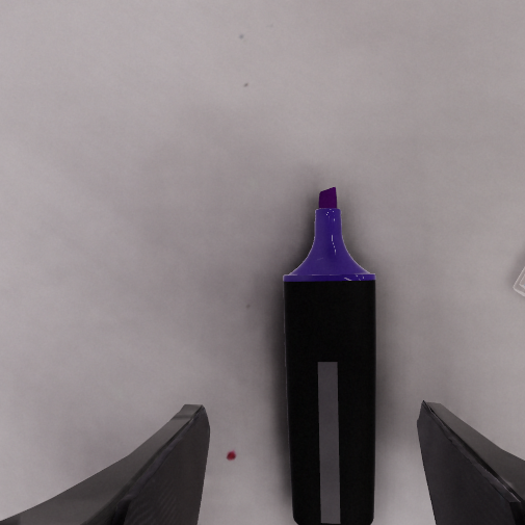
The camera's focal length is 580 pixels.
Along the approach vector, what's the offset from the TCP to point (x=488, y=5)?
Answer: About 101 mm
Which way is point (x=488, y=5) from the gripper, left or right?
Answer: Right
